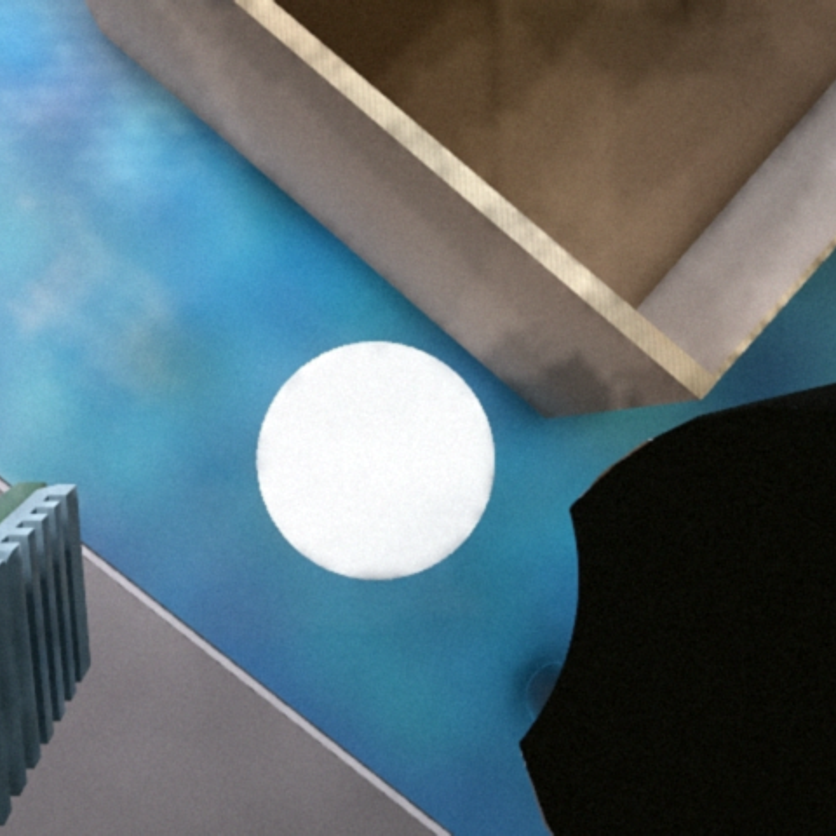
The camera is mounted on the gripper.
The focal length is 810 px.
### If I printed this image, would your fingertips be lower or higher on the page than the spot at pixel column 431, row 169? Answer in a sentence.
In the image, the fingertips appear lower than the spot at pixel column 431, row 169.

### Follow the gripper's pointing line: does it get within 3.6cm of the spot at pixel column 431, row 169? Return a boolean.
False

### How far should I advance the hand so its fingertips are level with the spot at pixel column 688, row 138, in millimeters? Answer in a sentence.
Along the tool axis, the spot at pixel column 688, row 138 sits beyond the tool tip by 201mm.

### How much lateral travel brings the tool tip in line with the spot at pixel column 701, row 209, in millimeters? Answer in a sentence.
The left/right gap between the gripper fingers and the spot at pixel column 701, row 209 measures 117mm right.

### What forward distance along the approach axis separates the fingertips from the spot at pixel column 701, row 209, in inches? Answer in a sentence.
The remaining forward travel before the fingers are even with the spot at pixel column 701, row 209 is 7.6in.

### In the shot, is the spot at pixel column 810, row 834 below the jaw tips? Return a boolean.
True.

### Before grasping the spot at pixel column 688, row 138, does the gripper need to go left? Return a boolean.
False

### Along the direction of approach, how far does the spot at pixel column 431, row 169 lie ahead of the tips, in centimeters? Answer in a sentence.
Along the tool axis, the spot at pixel column 431, row 169 sits beyond the tool tip by 8.4cm.

